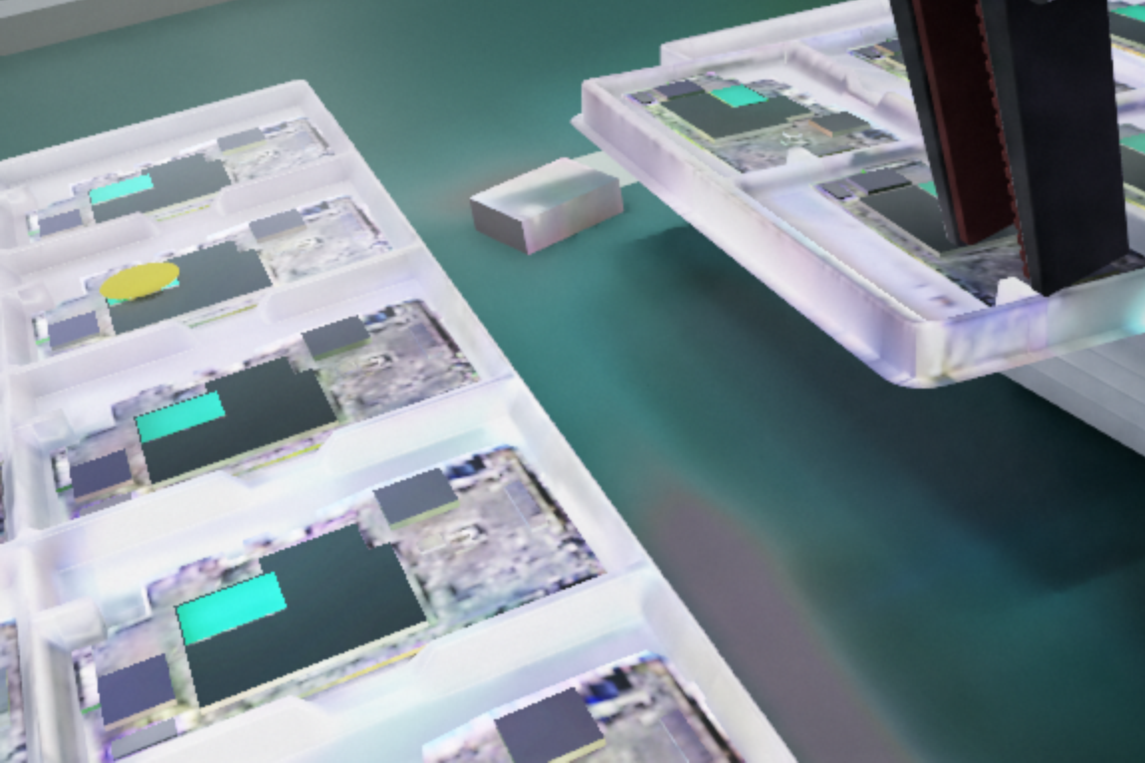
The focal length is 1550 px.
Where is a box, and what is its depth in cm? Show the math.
Pixel: (530, 208)
Opposite edges: (483, 233), (613, 177)
Size in pixels = √((613 - 483)² + (233 - 177)²) = 142 px
Actual size ≈ 5.5 cm
Depth = focal length · actual size / size in pixels = 1550 · 5.5 / 142 = 60.0 cm
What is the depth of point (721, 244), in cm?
43.0
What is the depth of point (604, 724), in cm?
25.7
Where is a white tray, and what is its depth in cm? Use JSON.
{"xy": [903, 319], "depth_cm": 34.9}
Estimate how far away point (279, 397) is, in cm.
36.4
